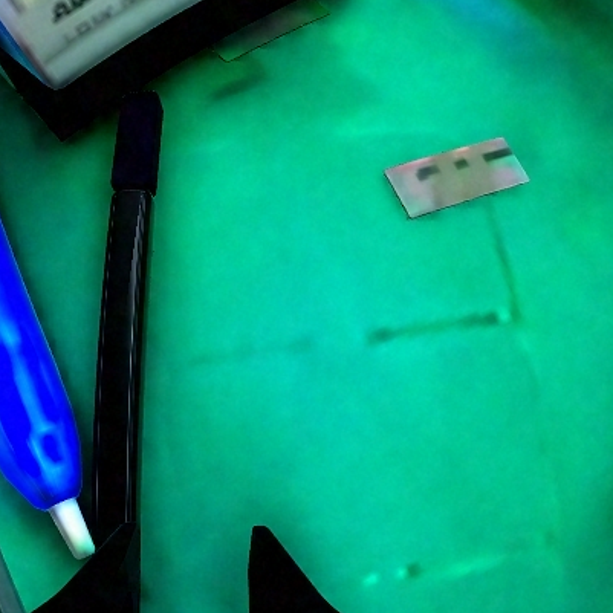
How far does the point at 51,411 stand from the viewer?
107mm

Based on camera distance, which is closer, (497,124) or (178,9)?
(178,9)

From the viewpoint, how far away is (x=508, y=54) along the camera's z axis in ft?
0.593

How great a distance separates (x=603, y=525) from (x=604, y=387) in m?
0.043

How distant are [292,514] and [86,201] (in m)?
0.113

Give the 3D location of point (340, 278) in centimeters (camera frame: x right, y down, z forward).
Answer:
(1.0, -0.8, 14.5)

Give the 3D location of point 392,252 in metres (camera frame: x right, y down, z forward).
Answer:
(0.026, -0.016, 0.149)

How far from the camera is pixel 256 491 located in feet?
0.414

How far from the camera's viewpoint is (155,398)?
5.15 inches

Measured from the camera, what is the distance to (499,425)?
0.450 ft

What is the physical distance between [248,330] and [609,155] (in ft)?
0.514

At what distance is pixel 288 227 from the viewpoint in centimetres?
14.9

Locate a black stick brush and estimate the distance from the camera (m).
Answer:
(120, 477), 0.116 m

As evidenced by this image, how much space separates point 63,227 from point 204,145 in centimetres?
5.1

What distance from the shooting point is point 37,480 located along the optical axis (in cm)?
10.0

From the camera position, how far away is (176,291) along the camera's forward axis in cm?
14.0

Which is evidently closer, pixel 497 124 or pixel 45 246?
pixel 45 246

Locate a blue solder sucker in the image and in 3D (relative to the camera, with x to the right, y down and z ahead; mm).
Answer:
(40, 468), at (-61, 37, 101)

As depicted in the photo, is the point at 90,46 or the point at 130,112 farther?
the point at 130,112
